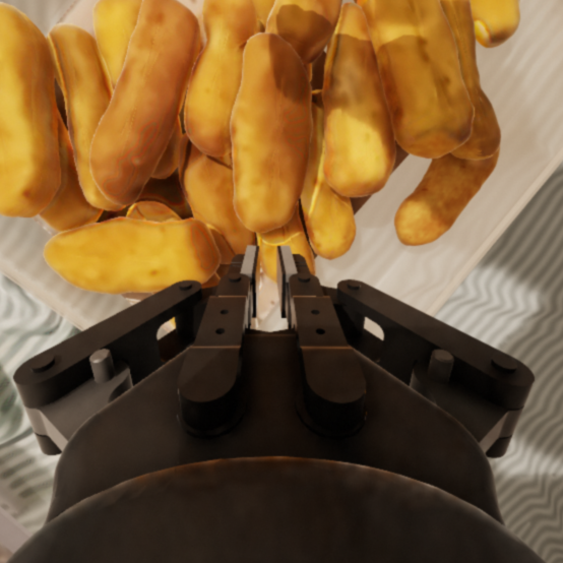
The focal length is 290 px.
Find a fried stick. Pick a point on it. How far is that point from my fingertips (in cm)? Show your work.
Where the fingertips would meet: at (268, 267), depth ~ 15.5 cm
Fried stick: at (262, 207), depth ~ 17.4 cm
Ahead = object depth - fingertip depth = 17.4 - 15.5 = 1.9 cm
Right of the fingertips ~ -0.3 cm
Down from the fingertips ~ -3.4 cm
Total distance = sqrt(ahead**2 + right**2 + down**2) = sqrt(1.9**2 + (-0.3)**2 + (-3.4)**2) = 3.9 cm
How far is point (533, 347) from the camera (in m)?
0.256
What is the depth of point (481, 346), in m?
0.079
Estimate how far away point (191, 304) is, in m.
0.107
